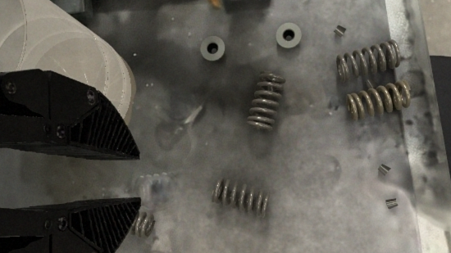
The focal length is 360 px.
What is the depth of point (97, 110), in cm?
15.0
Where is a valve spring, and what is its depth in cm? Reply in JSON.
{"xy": [266, 75], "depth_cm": 33.6}
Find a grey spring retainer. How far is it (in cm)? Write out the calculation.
Location: (293, 29)
Edges: (275, 35), (301, 35)
Size in the image = 301 - 275 = 26 px
Actual size ≈ 2.5 cm
Distance = focal length · actual size / size in the image = 360 · 2.5 / 26 = 34.6 cm
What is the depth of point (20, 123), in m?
0.107
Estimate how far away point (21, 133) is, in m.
0.107
